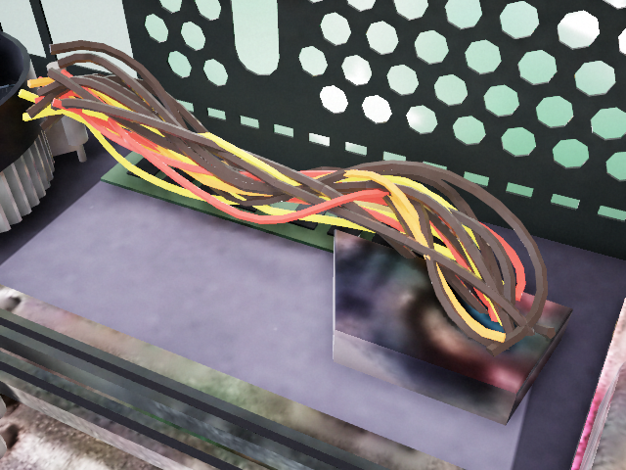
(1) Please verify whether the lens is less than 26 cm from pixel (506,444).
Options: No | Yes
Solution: Yes
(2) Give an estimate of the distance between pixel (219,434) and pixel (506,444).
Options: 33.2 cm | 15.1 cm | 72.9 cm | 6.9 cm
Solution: 6.9 cm
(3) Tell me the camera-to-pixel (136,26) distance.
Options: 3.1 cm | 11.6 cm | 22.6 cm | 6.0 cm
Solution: 22.6 cm
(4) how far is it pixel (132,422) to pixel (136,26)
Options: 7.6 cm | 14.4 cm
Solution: 14.4 cm
